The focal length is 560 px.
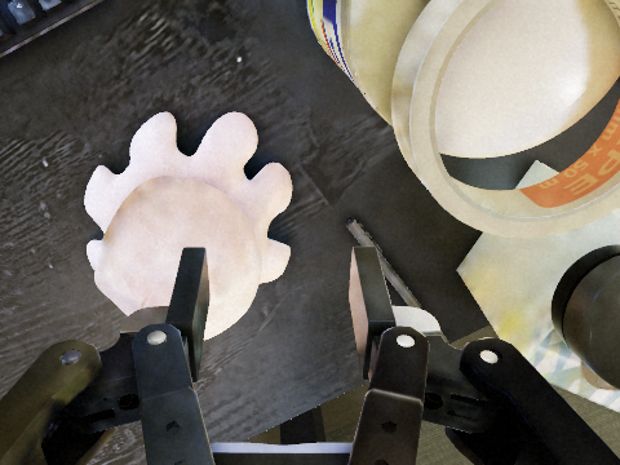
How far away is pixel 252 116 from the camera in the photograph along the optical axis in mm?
419

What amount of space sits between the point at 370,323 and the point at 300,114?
300 millimetres

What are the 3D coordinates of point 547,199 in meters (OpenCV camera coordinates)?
(0.090, -0.012, 0.219)

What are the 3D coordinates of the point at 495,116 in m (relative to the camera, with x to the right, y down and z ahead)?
(0.071, -0.044, 0.220)

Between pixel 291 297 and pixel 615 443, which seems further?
pixel 615 443

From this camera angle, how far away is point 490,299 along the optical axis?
16.88 inches

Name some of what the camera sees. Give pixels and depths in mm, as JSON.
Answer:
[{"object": "dark thin stick", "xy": [392, 275], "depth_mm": 476}]

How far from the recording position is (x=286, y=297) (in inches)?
19.18

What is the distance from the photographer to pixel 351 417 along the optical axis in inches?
59.05

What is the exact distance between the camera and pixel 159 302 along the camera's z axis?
352 mm

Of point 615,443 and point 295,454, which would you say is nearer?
point 295,454

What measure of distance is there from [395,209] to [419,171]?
26.7 cm

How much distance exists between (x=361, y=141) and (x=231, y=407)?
0.28m

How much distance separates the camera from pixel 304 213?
45.6cm

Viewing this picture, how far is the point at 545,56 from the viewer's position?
21.2 cm

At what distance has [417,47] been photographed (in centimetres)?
18.7

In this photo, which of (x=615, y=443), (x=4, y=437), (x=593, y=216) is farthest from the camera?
(x=615, y=443)

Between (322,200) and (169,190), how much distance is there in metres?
0.14
